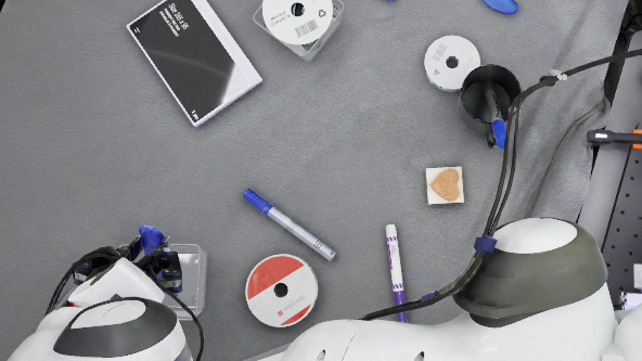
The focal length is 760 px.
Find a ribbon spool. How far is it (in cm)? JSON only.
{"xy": [320, 0], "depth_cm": 106.5}
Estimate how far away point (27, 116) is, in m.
1.142
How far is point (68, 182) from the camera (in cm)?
111.9
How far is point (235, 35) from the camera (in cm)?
115.9
